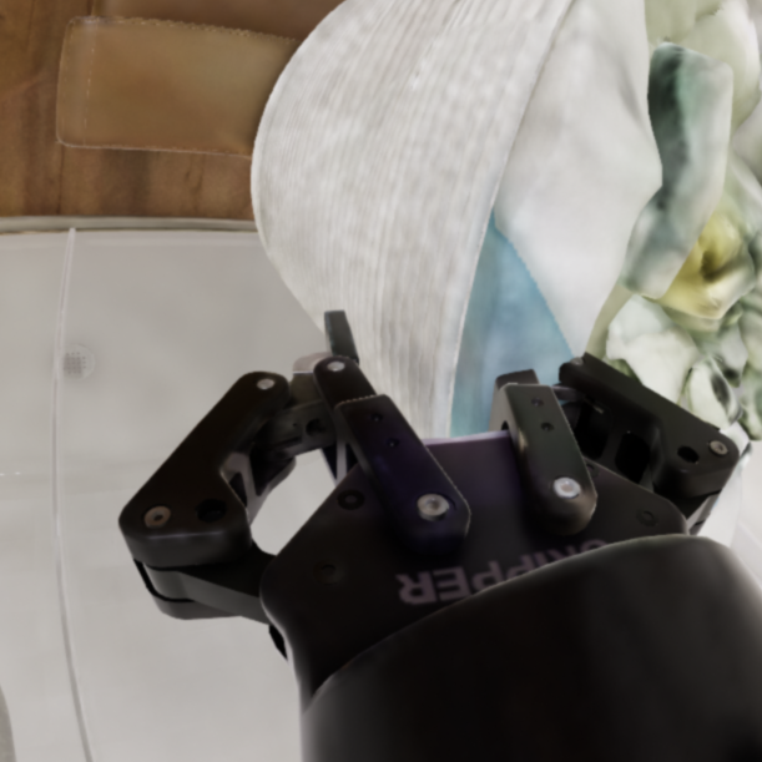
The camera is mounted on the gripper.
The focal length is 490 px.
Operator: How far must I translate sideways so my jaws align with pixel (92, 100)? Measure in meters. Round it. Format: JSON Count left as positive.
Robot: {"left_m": 0.18}
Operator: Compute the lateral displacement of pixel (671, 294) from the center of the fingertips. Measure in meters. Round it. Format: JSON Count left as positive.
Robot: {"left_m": -0.14}
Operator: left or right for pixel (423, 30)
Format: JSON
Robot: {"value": "right"}
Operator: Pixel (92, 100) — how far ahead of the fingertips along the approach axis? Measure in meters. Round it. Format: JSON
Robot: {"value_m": 0.22}
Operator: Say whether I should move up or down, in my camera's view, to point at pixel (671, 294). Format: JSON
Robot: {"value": "up"}
